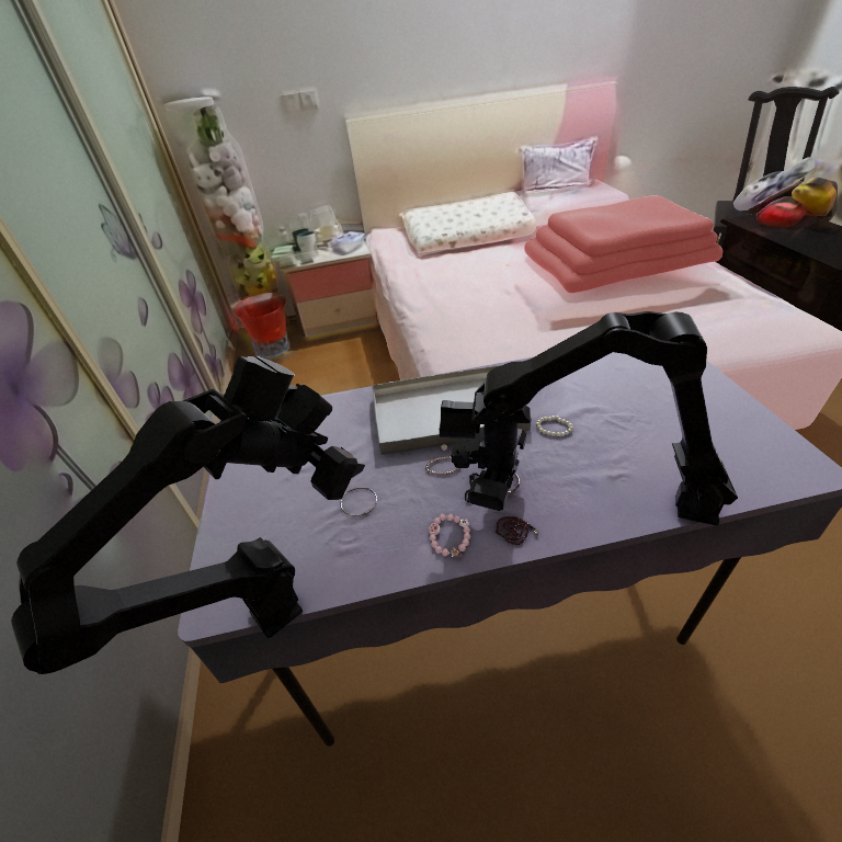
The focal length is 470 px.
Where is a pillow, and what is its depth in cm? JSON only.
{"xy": [462, 232], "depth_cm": 253.4}
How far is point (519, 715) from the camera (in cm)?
130.1
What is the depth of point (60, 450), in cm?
105.1
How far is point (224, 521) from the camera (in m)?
0.928
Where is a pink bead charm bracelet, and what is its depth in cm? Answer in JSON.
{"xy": [433, 528], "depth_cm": 85.8}
